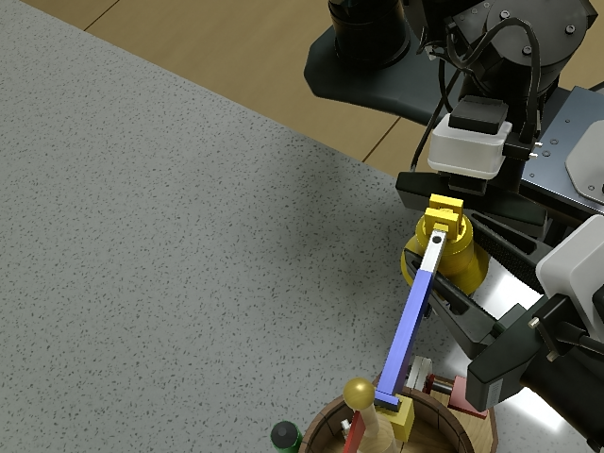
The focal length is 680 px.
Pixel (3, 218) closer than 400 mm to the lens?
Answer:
No.
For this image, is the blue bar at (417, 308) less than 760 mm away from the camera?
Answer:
Yes.
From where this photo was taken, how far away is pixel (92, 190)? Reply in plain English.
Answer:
Pixel (92, 190) sits about 758 mm away.
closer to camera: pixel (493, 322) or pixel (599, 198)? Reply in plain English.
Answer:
Going with pixel (493, 322).
